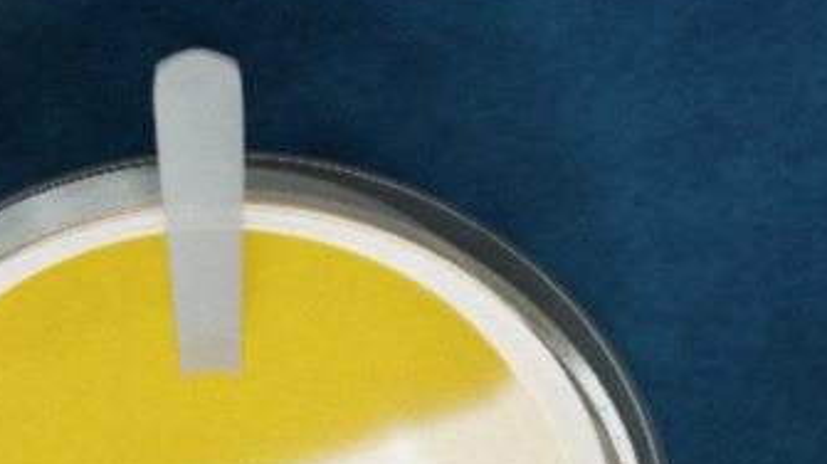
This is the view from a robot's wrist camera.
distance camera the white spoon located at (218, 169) about 20.6 cm
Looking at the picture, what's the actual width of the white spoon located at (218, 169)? about 1.0 cm
